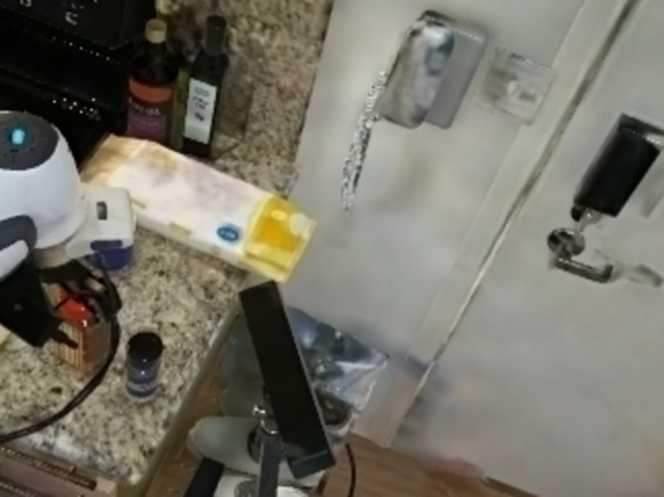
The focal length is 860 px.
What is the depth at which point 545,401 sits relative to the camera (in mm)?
1792

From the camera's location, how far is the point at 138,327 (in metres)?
1.251

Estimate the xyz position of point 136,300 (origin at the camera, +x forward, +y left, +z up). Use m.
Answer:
(1.277, 0.278, -0.074)

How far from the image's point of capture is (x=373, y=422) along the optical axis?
2.093m

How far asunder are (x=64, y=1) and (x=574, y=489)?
1523 mm

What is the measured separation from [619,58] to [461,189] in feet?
1.249

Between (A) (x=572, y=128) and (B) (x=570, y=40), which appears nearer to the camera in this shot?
(B) (x=570, y=40)

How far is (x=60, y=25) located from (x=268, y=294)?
0.713 m

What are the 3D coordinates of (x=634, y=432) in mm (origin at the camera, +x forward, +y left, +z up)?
(1773, -628, -382)

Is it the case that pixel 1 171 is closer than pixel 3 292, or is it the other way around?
pixel 1 171

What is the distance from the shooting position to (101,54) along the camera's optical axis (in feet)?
4.438

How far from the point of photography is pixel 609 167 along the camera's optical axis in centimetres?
125.1

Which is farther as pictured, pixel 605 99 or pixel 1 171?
pixel 605 99

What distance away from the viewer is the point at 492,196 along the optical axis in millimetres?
1429

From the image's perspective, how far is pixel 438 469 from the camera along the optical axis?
2.144m

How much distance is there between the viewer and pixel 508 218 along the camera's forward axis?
1442 millimetres

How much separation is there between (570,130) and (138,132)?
2.217ft
